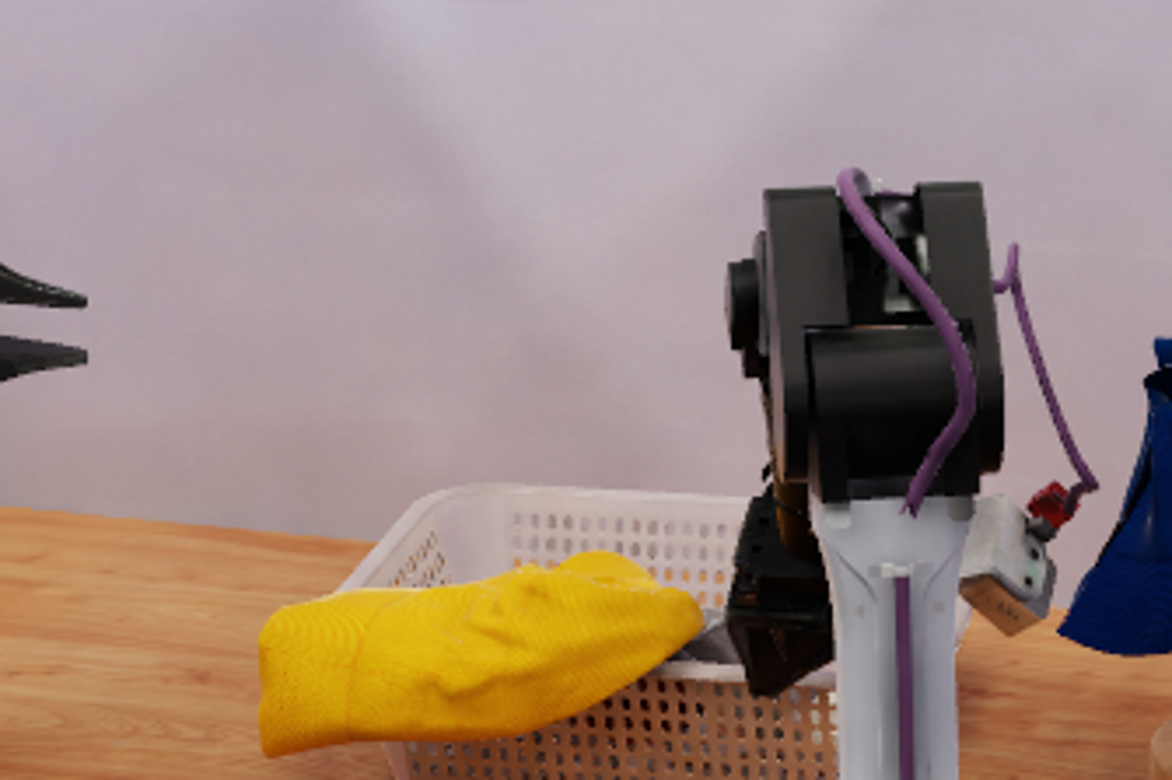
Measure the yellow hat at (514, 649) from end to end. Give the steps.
Physical size ≈ 23.6 cm
Opposite edges: (262, 690), (703, 619)
Size in the image = √((703 − 262)² + (690 − 619)²) = 447 px
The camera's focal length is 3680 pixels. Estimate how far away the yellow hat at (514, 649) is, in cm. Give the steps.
Depth = focal length × physical size / size in the image = 3680 × 23.6 / 447 = 194.3 cm
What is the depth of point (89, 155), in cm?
241.1
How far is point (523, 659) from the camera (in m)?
1.909
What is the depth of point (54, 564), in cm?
241.1
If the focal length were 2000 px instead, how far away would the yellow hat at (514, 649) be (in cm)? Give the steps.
Depth = focal length × physical size / size in the image = 2000 × 23.6 / 447 = 105.6 cm
